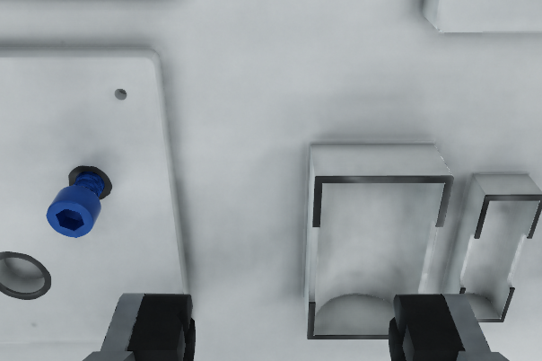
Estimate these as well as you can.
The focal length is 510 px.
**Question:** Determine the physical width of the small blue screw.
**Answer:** Best guess: 0.012 m.

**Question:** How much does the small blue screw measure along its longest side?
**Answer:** That's around 0.021 m.

